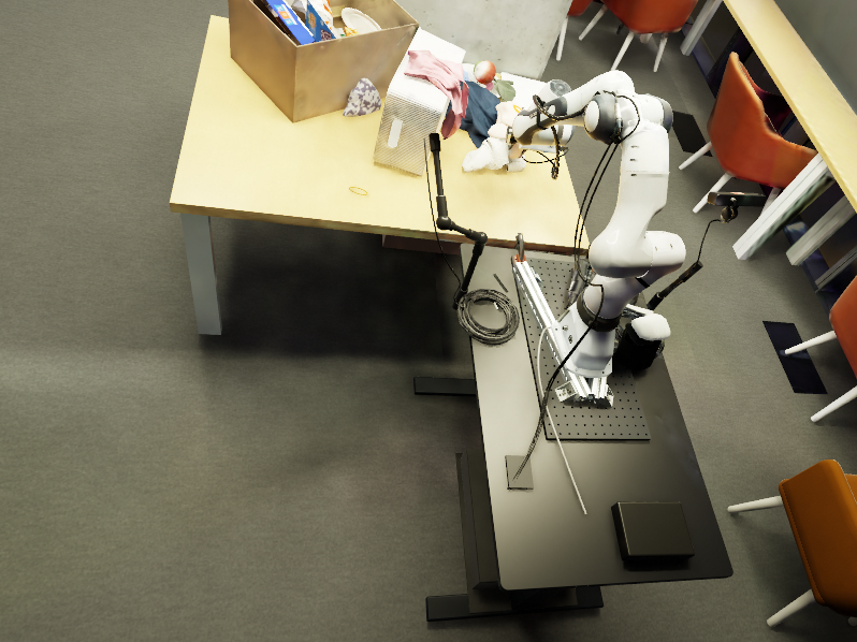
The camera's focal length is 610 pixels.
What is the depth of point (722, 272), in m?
3.36
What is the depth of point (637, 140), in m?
1.36
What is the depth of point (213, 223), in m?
2.52
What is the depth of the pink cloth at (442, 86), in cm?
191.6
